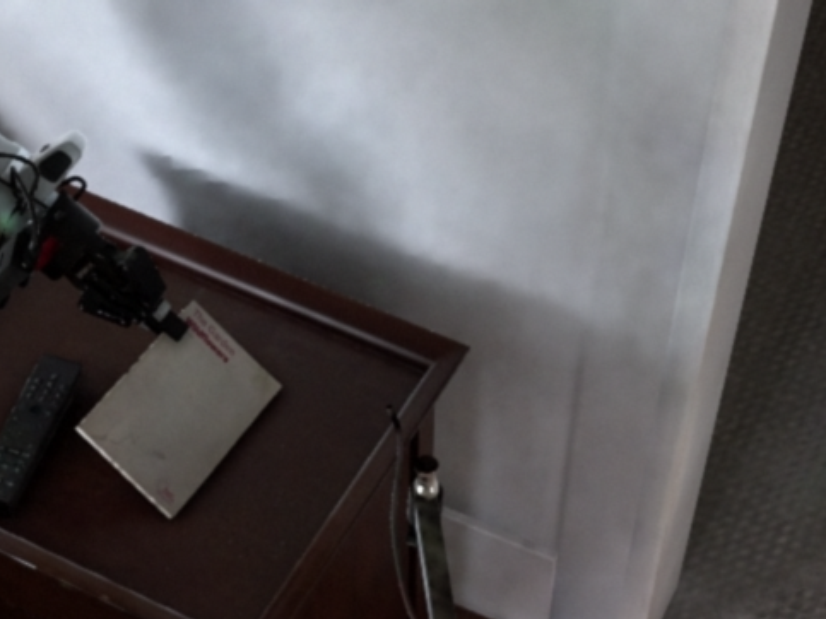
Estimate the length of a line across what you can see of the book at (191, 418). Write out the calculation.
Physical span ≈ 12.3 cm
Edges: (133, 366), (227, 451)
Span in the image = √((227 - 133)² + (451 - 366)²) = 127 px
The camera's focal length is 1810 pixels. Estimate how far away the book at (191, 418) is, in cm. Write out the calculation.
Distance from the camera = focal length · physical span / span in the image = 1810 · 12.3 / 127 = 175.3 cm
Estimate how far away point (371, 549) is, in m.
1.914
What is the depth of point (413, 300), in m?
2.010
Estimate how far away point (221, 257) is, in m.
1.894
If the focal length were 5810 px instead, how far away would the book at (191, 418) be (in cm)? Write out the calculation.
Distance from the camera = focal length · physical span / span in the image = 5810 · 12.3 / 127 = 562.7 cm
